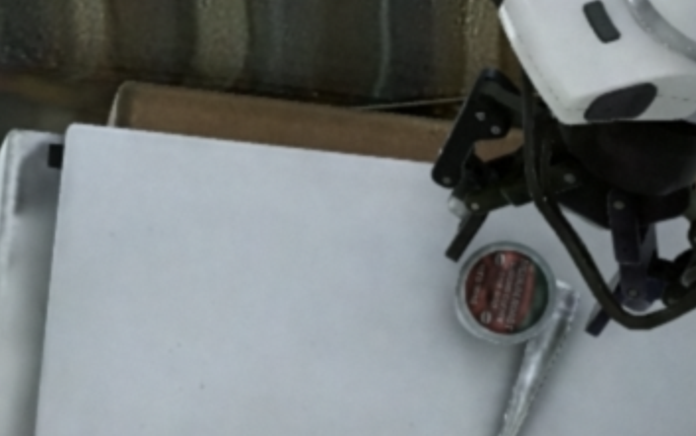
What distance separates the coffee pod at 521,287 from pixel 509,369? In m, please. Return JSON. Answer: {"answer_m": 0.06}
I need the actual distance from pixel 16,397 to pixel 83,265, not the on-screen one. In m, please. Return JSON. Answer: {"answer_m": 0.07}
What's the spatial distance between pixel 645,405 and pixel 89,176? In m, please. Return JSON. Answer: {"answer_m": 0.30}
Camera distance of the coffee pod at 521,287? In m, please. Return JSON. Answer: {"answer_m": 1.54}
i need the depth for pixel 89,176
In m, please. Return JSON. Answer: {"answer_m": 1.57}
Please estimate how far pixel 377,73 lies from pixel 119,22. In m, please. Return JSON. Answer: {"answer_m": 0.14}
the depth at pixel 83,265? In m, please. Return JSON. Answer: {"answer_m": 1.56}
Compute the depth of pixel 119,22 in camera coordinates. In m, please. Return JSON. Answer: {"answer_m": 1.63}
